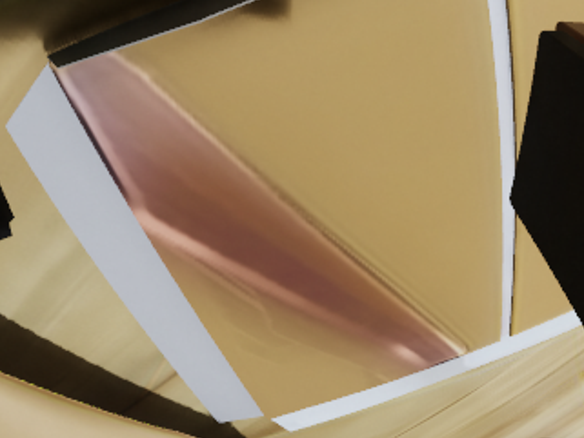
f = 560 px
(1) For this image, determine the depth of pixel x=421, y=251. Answer in centimetres.
Solution: 18.7 centimetres
(2) Give the depth of pixel x=337, y=55 relative to the camera. Answer in centimetres.
Solution: 13.1 centimetres
(3) Which one is deeper in the image, pixel x=495, y=328 or pixel x=492, y=213?
Solution: pixel x=495, y=328
(4) From the camera, how far is pixel x=373, y=113? Answer in centimetres.
Solution: 14.5 centimetres
(5) Please tell me the depth of pixel x=452, y=108 as seen from the camera. Answer in centimetres.
Solution: 14.8 centimetres
(6) What distance separates pixel x=246, y=226 from pixel x=495, y=328? Answer in centimetres.
Solution: 13.4 centimetres
